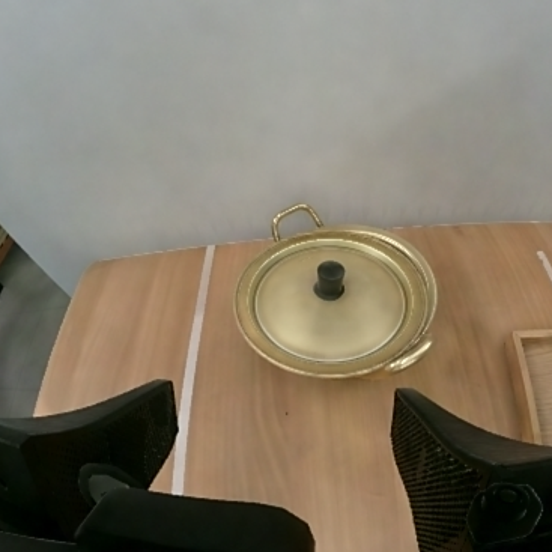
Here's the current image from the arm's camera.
Query: checking depth order, the surface at [328, 160] or the gold pot lid seen at [310, 330] nearer the camera?
Result: gold pot lid seen at [310, 330]
Query: What's farther from the viewpoint: the surface at [454, 241] or the surface at [438, 494]?
Result: surface at [454, 241]
Query: Tell me the distance from the camera to the surface at [97, 109]. Measure in meters.
Result: 0.311
Query: How far away from the viewer does the surface at [527, 340] sit in meters?
Result: 0.287
